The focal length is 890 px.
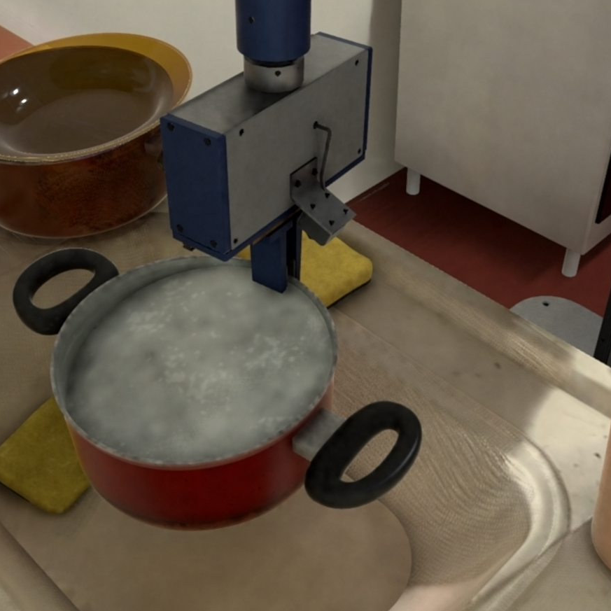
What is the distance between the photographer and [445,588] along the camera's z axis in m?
0.630

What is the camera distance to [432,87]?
201.7 centimetres

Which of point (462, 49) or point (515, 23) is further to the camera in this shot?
point (462, 49)

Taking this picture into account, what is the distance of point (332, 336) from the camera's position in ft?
1.908

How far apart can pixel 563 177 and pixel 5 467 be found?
1.454 metres

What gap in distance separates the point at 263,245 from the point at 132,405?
0.446ft

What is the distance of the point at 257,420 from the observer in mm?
554

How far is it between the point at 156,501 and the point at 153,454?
0.029 m

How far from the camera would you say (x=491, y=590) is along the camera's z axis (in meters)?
0.547

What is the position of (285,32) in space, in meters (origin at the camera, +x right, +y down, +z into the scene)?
(-0.011, -0.152, 0.494)

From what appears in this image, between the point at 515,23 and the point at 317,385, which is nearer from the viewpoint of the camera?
the point at 317,385

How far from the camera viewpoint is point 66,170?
0.751 metres

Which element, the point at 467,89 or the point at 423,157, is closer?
the point at 467,89

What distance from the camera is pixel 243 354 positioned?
589 millimetres

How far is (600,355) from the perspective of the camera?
121.9 cm

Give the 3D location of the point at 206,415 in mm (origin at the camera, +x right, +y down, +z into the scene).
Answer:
(-62, 69, 562)

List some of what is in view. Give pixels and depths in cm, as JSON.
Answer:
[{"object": "small red pot", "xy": [211, 371], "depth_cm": 58.4}]

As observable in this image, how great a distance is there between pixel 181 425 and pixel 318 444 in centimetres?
9.2
